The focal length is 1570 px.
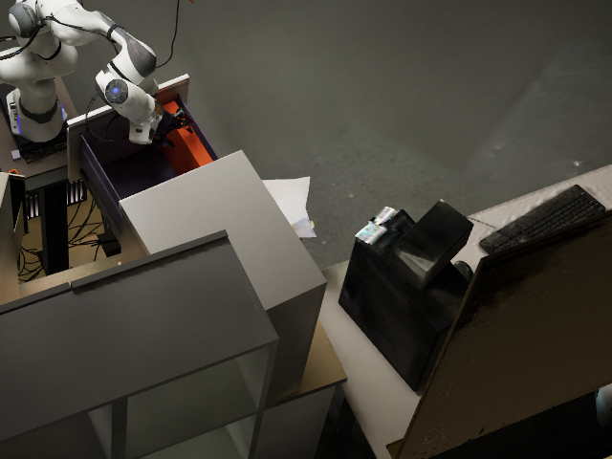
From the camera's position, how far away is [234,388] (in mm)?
3788

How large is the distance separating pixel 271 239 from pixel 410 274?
0.62 meters

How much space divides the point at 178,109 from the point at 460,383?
42.80 inches

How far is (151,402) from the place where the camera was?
3745mm

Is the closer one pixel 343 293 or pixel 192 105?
pixel 343 293

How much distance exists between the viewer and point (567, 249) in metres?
3.78

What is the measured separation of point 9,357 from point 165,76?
3.14 meters

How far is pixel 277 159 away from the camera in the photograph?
6.24m

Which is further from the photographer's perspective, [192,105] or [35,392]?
[192,105]

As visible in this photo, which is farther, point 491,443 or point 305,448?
point 491,443

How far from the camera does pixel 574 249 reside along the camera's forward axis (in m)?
3.80

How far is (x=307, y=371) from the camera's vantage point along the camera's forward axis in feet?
15.69

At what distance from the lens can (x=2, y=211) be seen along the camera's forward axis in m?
4.11

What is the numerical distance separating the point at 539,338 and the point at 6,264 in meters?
1.47

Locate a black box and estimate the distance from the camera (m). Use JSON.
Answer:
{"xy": [410, 254], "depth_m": 4.622}

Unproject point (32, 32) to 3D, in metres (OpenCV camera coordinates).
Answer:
(-0.774, -0.560, 4.459)

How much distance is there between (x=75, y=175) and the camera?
4.60 metres

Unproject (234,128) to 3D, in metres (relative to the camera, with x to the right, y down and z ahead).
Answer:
(-0.285, -0.404, 6.291)
